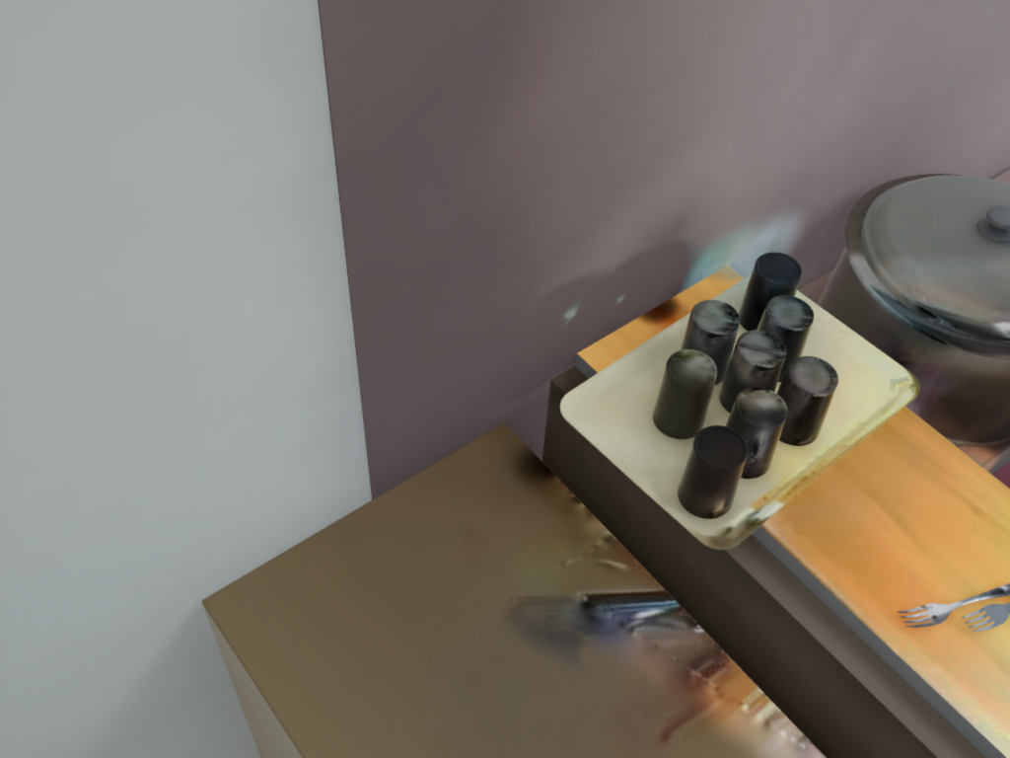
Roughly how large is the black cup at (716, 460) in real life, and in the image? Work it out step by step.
True size ≈ 12.2 cm
Edges: (698, 517), (727, 427)
Size in pixels = sqrt((727 - 698)^2 + (517 - 427)^2) = 95 px
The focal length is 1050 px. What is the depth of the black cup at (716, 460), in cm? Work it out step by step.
Depth = focal length * true size / size in pixels = 1050 * 12.2 / 95 = 134.8 cm
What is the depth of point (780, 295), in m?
1.45
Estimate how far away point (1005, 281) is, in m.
1.50
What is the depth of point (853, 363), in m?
1.49
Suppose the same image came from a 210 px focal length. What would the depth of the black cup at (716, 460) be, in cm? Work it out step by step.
Depth = focal length * true size / size in pixels = 210 * 12.2 / 95 = 27.0 cm
